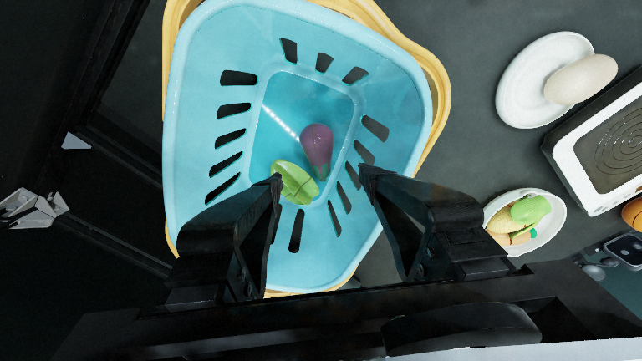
Q: Depth to pixel x=343, y=229, please. A rough figure will do.
A: ~0.24 meters
Q: does the toy star fruit at x=303, y=192 sit closer to the lens than the toy eggplant at x=314, y=144 does
Reply YES or NO.
A: NO
Q: Compute the depth difference, pixel x=557, y=206 minus pixel x=231, y=203. A rough figure will do.
A: ~0.22 meters
Q: Tell me the distance from the viewpoint to pixel x=43, y=37. A rough figure will do.
A: ~0.19 meters
Q: Estimate depth: pixel x=158, y=83. A rough figure will do.
A: ~0.25 meters
Q: I need to know: is pixel x=613, y=23 over 0.5 meters from the camera? Reply YES or NO.
A: NO
Q: From the camera, how far is pixel x=568, y=265? A rough figure will do.
A: ~0.07 meters
